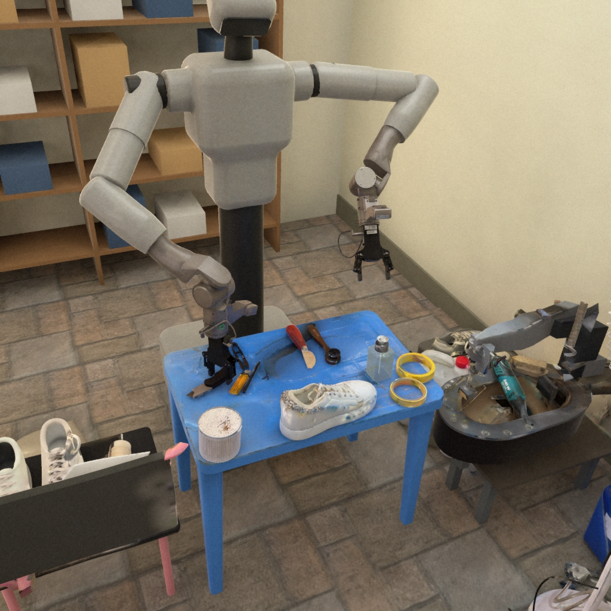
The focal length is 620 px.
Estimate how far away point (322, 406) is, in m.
1.405
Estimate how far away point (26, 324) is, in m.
2.692
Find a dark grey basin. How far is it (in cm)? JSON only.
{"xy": [544, 451], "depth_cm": 185.6}
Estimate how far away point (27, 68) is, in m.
2.633
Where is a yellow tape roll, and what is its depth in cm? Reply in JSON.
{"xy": [424, 391], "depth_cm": 155.9}
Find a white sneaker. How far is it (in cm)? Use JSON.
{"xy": [323, 403], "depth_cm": 140.8}
